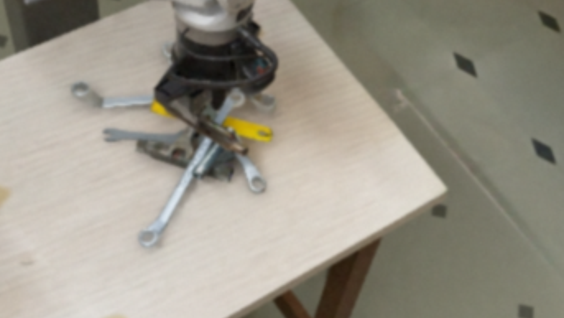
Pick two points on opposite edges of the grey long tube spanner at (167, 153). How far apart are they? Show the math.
True size ~ 6.7 cm
Endpoints: (136, 144), (189, 161)
Size in pixels = sqrt((189 - 136)**2 + (161 - 144)**2) = 56 px
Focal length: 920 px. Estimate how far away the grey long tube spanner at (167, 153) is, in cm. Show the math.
Depth = focal length * true size / size in pixels = 920 * 6.7 / 56 = 110.1 cm
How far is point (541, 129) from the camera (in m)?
2.19
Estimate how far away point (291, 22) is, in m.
1.26
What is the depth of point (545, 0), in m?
2.39
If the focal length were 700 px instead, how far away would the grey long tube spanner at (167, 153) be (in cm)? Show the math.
Depth = focal length * true size / size in pixels = 700 * 6.7 / 56 = 83.8 cm
